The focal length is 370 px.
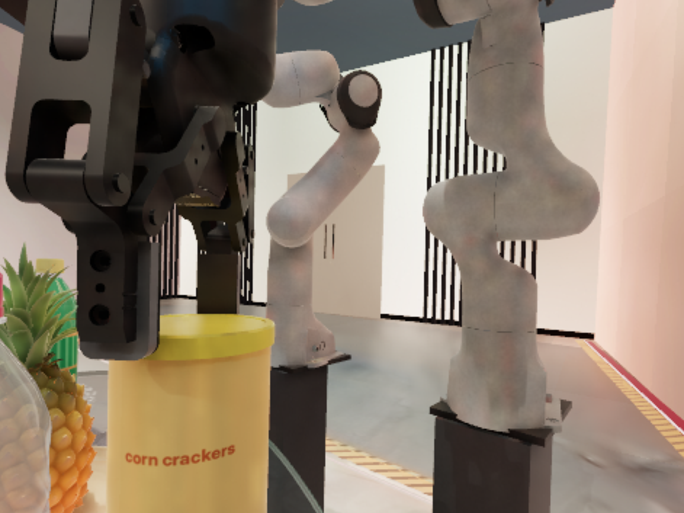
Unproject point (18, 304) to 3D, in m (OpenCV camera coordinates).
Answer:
(-0.268, 0.040, 0.313)

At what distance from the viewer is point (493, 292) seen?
546 mm

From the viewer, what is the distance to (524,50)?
1.776 ft

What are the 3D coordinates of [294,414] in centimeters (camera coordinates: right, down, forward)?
(-10.8, 35.9, 83.1)

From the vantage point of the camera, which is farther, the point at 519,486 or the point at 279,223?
the point at 279,223

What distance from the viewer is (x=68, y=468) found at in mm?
307

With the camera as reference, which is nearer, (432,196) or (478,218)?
(478,218)

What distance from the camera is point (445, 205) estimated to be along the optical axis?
0.60 m

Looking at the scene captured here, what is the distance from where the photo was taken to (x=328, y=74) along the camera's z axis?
875 mm

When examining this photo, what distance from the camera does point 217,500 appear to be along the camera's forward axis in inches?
5.57

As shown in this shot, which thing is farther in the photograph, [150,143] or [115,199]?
[150,143]

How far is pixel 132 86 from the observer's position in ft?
0.35

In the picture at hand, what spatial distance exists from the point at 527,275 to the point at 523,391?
17.0 centimetres

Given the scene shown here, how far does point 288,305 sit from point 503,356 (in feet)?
1.59

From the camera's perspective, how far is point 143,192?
0.12 metres

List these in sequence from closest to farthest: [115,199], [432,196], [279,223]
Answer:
[115,199] < [432,196] < [279,223]

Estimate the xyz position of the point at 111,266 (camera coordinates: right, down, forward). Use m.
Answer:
(-0.068, 0.003, 0.111)

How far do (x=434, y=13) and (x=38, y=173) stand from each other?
60.1 centimetres

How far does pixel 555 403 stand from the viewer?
618 millimetres

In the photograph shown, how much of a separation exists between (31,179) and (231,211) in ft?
0.35

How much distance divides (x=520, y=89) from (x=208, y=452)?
1.941ft

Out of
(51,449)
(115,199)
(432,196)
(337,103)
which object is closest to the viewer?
(115,199)

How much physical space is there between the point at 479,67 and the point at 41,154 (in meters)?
0.60
